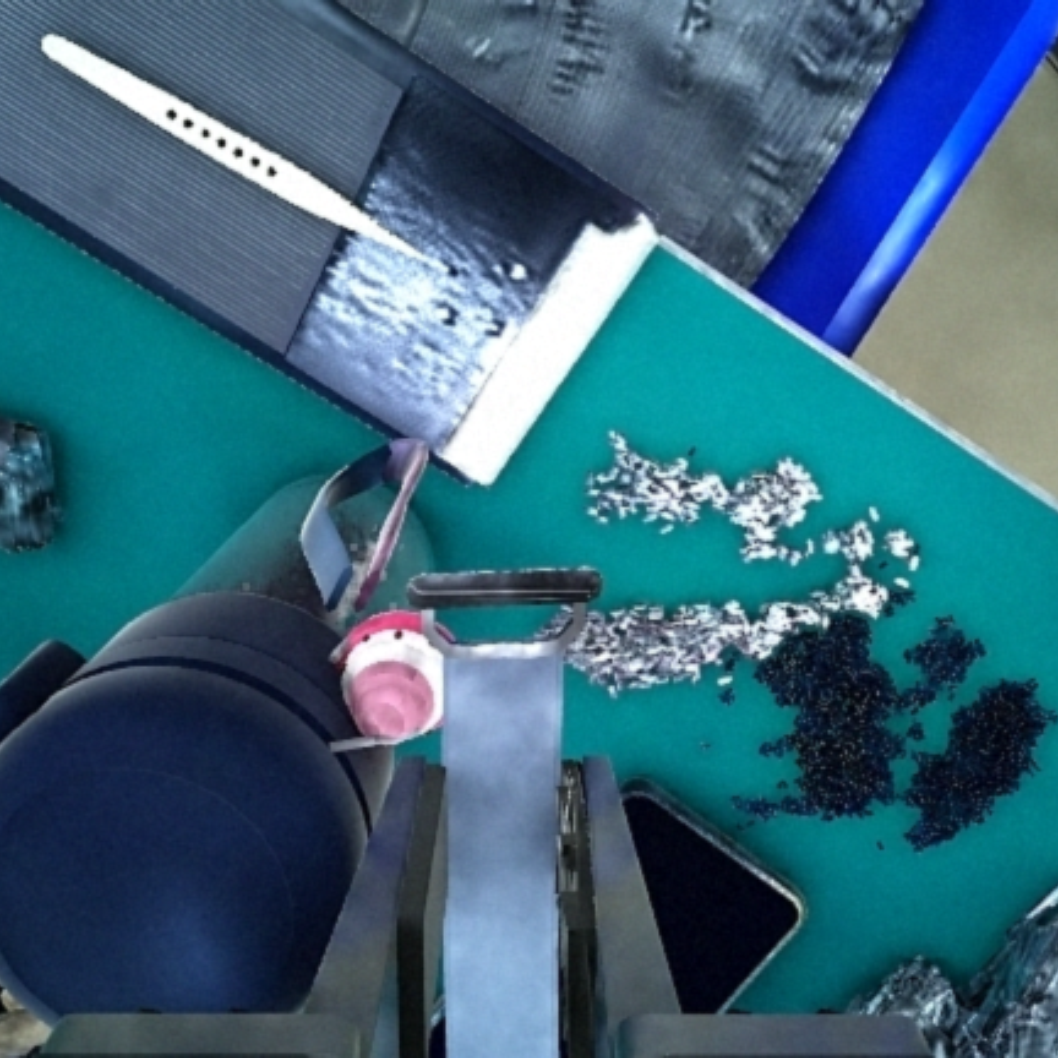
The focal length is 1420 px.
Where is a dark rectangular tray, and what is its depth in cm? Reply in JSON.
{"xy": [500, 228], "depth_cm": 43.5}
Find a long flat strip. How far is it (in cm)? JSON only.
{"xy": [493, 699], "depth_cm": 19.9}
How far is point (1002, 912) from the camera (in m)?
0.501
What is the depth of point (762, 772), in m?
0.490
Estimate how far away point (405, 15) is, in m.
0.621
